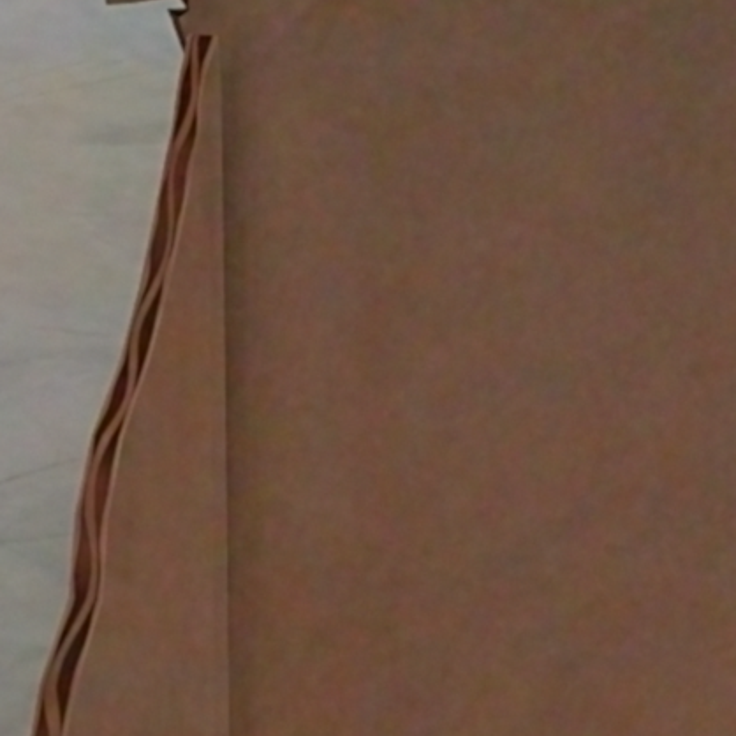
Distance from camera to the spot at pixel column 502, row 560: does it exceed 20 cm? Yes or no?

no

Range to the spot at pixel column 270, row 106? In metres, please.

About 0.093 m.

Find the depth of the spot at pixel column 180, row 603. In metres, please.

0.089 m.

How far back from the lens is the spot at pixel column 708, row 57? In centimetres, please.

Approximately 11.1 cm.

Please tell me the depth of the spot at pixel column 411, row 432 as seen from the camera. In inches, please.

I'd say 4.3 in.

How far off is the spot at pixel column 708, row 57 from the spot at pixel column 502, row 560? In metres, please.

That's roughly 0.033 m.

